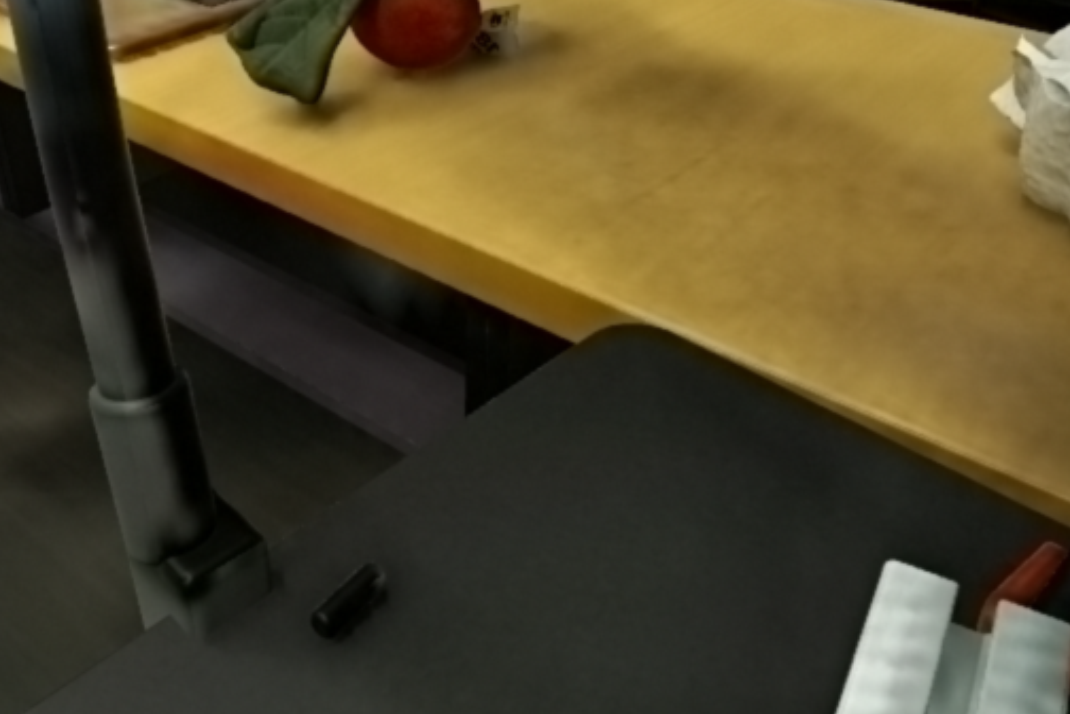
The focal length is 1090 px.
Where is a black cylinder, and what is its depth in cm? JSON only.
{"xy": [347, 600], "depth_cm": 29.5}
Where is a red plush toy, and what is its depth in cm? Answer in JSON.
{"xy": [300, 20], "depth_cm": 58.8}
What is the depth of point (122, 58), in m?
0.68
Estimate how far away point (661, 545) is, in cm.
32.2
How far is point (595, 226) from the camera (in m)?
0.51
